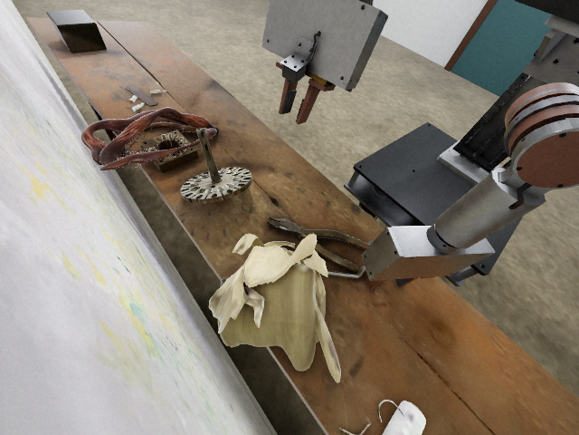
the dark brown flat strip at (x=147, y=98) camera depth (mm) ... 624
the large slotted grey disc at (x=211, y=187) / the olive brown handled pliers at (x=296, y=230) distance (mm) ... 183
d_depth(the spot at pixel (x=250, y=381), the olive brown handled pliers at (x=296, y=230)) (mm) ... 244
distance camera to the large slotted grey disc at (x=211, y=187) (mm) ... 437
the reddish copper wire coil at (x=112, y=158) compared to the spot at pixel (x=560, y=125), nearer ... spot at pixel (x=560, y=125)
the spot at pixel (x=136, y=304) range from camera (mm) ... 193
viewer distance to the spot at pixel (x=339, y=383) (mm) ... 330
